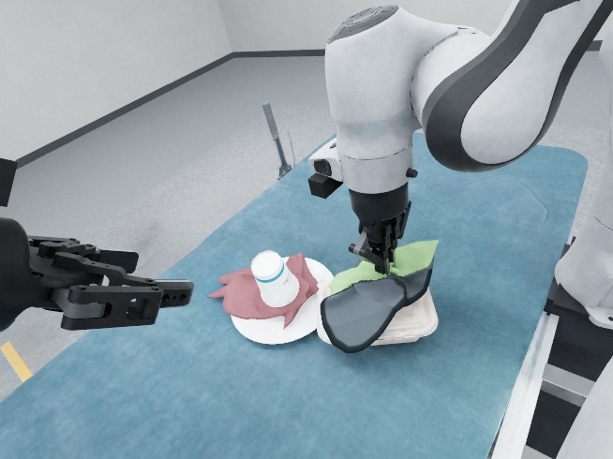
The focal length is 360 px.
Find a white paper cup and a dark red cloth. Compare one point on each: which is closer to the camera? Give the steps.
White paper cup: at (270, 267), depth ≈ 58.9 cm
Dark red cloth: at (234, 294), depth ≈ 68.7 cm
Comparison: 58.9 < 68.7
Answer: white paper cup
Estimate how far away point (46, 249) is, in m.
0.26
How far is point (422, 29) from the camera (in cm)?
33.8
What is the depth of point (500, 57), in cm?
26.2
